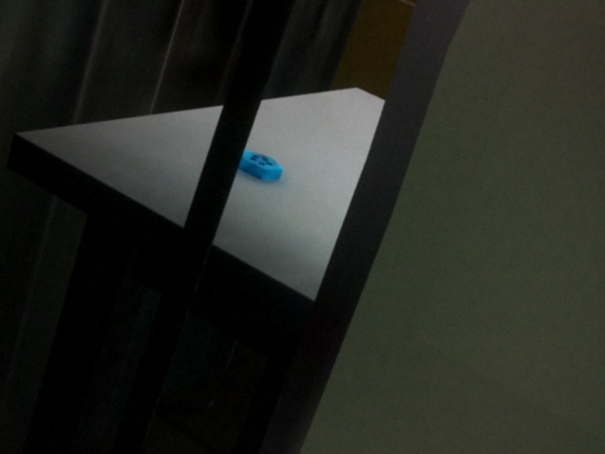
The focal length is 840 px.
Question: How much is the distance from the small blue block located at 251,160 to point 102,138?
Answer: About 111 mm

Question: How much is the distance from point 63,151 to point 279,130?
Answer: About 263 mm

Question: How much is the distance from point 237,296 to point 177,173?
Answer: About 125 mm

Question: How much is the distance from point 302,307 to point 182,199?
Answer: About 119 mm

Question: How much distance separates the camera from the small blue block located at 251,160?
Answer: About 630 mm

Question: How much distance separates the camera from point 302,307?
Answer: About 476 mm

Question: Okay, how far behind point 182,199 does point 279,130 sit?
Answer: About 226 mm

